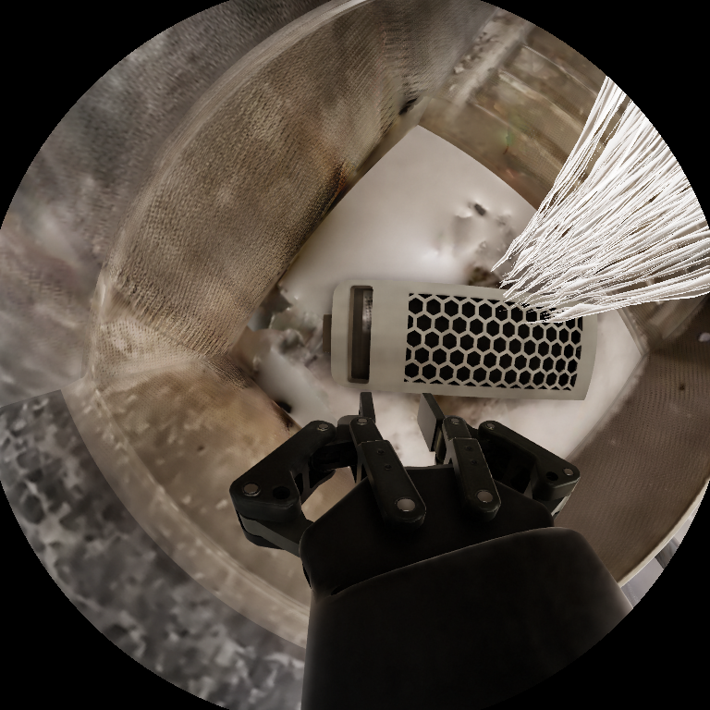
Tell me the distance from the viewpoint to the spot at (x=337, y=175).
roughly 18.9 centimeters

Give me the range from the camera to the spot at (x=410, y=135).
roughly 19.5 centimeters

Compare the spot at (x=409, y=583) with the spot at (x=232, y=283): which one is closer to the camera?
the spot at (x=409, y=583)

What's the z-distance of the spot at (x=178, y=495) from the camera?
roughly 12.5 centimeters

At what distance from the camera does the spot at (x=135, y=332) appear?
roughly 14.1 centimeters

